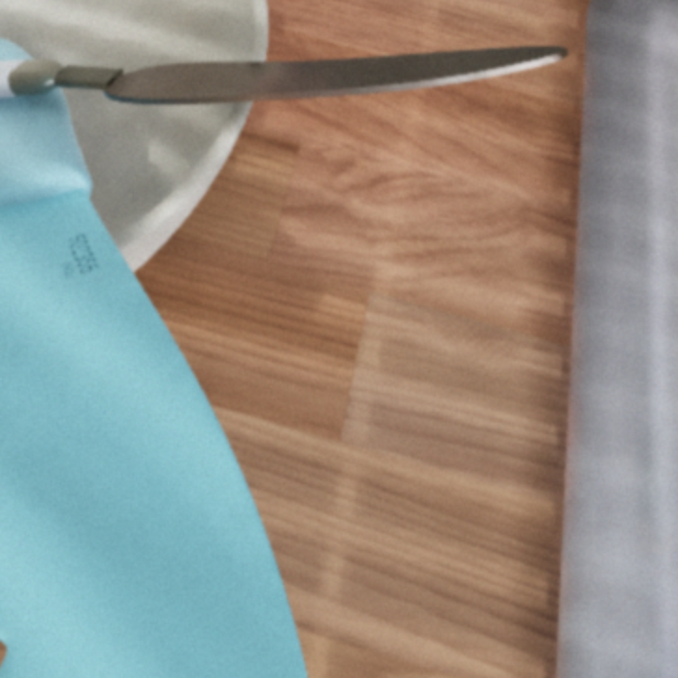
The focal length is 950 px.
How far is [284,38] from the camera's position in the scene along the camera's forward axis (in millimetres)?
344

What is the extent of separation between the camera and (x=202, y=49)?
0.864ft

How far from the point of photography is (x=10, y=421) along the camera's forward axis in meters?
0.141

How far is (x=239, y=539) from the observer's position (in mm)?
118

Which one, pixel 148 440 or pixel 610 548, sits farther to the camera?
pixel 610 548

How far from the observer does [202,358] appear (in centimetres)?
27.8

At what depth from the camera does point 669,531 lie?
10.75 inches

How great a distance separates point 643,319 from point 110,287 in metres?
0.187

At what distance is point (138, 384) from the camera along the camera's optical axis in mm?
143

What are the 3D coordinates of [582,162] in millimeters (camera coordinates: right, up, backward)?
(83, 61, -330)

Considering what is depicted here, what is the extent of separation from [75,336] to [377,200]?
177 mm

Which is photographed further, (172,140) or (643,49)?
(643,49)

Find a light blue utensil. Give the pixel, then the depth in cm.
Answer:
(151, 533), 12.0 cm

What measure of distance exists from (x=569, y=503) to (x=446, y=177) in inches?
4.58

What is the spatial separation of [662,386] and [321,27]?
0.174 m

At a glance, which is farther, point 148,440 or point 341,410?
point 341,410

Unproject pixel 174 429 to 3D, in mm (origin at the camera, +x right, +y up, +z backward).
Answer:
(-23, -12, -134)

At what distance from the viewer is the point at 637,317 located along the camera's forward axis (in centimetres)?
29.9
